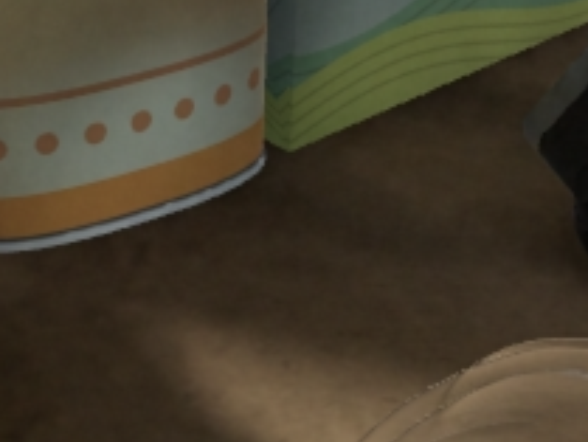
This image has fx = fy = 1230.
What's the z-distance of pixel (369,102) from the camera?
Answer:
40.4 centimetres.
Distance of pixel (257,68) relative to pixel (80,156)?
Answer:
6.1 centimetres.
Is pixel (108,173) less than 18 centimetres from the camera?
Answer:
No.
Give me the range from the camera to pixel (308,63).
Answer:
37.4 centimetres.
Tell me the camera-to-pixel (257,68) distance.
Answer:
35.7 centimetres.
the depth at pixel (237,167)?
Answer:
36.6 centimetres.
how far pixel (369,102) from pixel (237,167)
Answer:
6.0 centimetres.
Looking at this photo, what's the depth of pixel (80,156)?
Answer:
32.7 centimetres.
